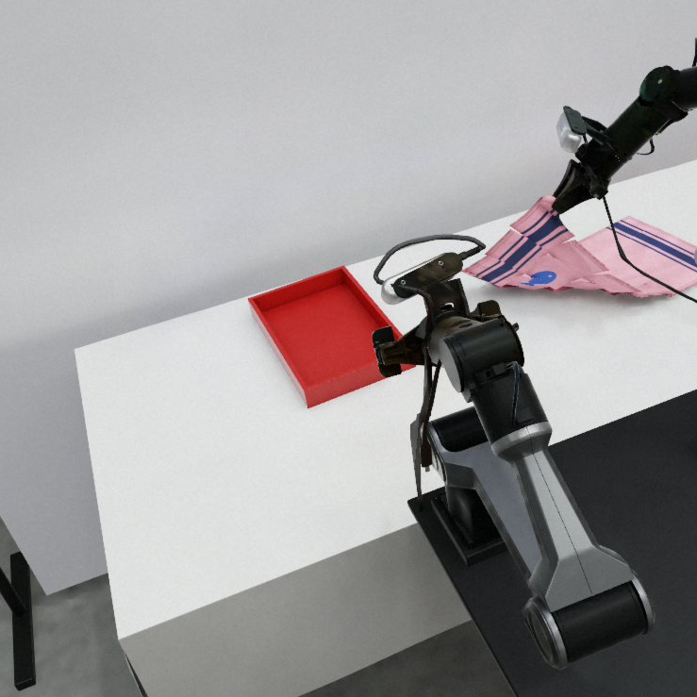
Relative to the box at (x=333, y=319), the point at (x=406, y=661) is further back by 0.26 meters.
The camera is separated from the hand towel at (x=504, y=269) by 1.48 meters.
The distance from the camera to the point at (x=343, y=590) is 1.21 meters.
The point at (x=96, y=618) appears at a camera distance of 2.08 meters.
